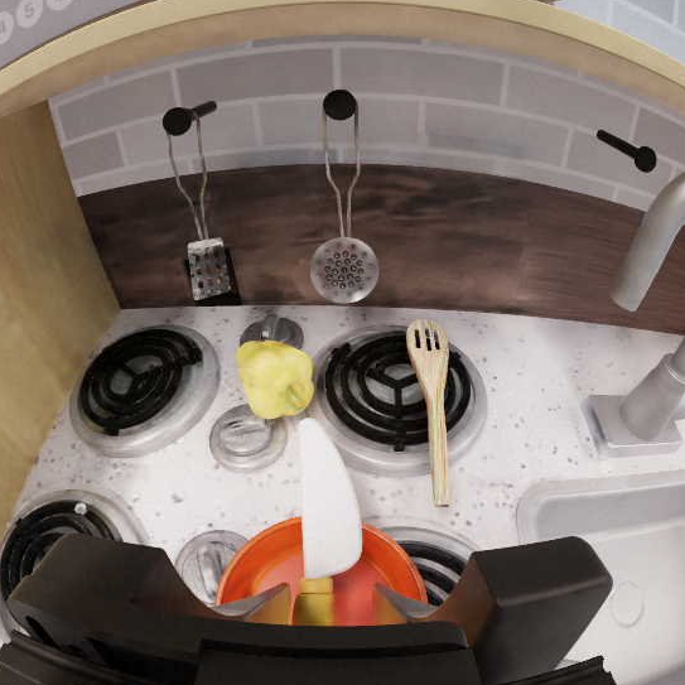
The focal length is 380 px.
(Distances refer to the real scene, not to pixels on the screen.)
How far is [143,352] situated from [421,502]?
0.242m

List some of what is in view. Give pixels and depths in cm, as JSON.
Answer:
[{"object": "yellow bell pepper", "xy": [289, 376], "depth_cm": 22.8}, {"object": "wooden utensil", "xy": [432, 386], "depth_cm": 24.7}, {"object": "toy utensil", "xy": [316, 603], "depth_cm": 12.9}, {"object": "stove knob", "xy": [249, 437], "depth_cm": 23.1}, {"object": "tap spout", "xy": [655, 244], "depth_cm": 13.4}]

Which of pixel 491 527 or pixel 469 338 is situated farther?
pixel 469 338

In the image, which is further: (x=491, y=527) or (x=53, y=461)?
(x=53, y=461)

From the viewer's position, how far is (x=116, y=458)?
0.744ft

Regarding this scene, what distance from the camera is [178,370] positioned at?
0.868 ft

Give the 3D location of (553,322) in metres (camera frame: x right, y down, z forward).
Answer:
(0.209, -0.024, 0.337)

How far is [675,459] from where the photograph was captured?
0.710ft

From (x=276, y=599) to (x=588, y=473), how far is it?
22.6cm

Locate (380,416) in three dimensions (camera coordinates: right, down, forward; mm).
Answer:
(24, 47, 234)

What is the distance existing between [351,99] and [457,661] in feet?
0.710

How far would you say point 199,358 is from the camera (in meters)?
0.287

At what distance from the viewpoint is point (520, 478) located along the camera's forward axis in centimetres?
21.8

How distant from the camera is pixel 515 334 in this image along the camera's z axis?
0.322 m

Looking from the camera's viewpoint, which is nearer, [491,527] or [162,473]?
[491,527]

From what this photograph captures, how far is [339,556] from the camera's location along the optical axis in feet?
0.473

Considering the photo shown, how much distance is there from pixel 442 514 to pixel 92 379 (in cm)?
27.7

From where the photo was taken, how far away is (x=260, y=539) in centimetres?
14.9
